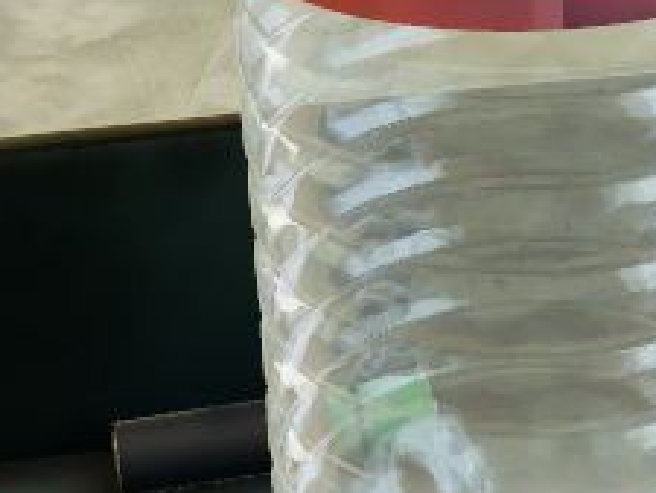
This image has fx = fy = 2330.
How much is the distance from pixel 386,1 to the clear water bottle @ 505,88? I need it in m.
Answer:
Around 0.014 metres
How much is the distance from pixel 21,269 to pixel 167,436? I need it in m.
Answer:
Around 0.030 metres
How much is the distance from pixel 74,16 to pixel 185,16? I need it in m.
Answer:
Around 0.023 metres
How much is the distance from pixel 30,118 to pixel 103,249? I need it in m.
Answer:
Around 0.131 metres
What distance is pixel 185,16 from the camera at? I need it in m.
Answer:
Around 0.484 metres
